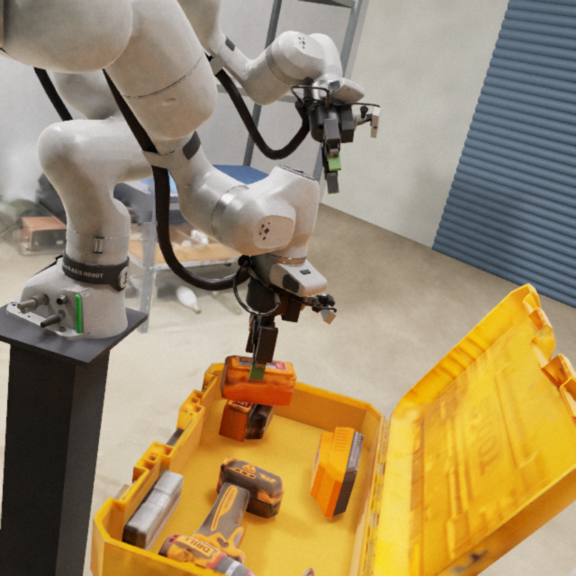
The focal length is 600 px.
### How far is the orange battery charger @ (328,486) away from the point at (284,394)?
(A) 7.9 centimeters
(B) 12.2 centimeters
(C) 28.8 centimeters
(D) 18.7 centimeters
D

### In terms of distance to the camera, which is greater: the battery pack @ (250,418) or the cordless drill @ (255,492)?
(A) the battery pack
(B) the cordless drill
A

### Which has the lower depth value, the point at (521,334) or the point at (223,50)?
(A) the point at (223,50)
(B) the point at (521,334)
B

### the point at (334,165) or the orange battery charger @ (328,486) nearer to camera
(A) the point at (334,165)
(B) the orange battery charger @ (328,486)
B

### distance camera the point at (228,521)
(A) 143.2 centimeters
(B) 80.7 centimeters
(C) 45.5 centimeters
B

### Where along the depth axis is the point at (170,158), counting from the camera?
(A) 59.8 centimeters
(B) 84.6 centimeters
B

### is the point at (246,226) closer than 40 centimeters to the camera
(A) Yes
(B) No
B

